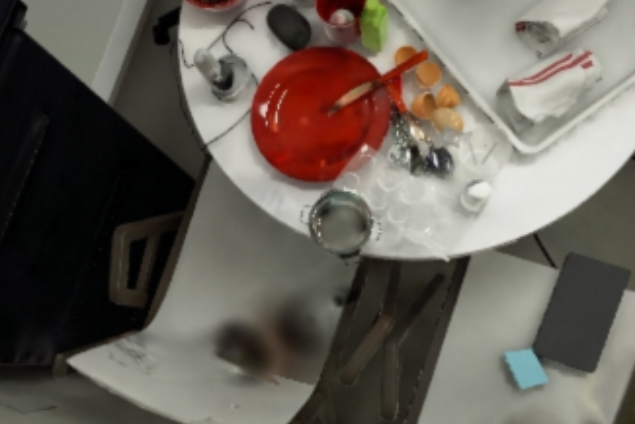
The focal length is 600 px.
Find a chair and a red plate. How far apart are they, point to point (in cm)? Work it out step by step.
Chair: pixel (221, 342), depth: about 134.4 cm
Red plate: pixel (301, 122), depth: about 110.8 cm
Difference across the image: about 47.3 cm
Depth difference = 134.4 - 110.8 = 23.6 cm
Distance = sqrt(difference across the image^2 + depth difference^2) = sqrt(47.3^2 + 23.6^2) = 52.9 cm
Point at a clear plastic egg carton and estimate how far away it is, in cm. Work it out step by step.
Location: (430, 225)
Edges: (346, 165), (460, 235)
Span in pixels = sqrt((460 - 346)^2 + (235 - 165)^2) = 134 px
Physical span: about 23.0 cm
Distance from the camera = focal length * physical span / span in pixels = 600 * 23.0 / 134 = 103.0 cm
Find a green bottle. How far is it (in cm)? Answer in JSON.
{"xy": [378, 16], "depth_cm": 102.6}
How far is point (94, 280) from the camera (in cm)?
149.2
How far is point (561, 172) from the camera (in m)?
1.03
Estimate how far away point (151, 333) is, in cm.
134.0
